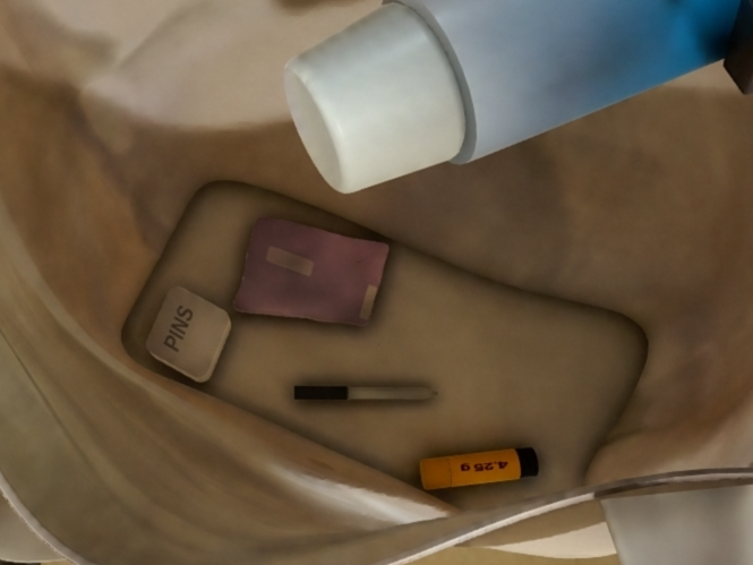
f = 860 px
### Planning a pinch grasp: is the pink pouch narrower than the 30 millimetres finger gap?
No.

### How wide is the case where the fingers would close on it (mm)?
About 40 millimetres.

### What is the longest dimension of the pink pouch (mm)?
About 78 millimetres.

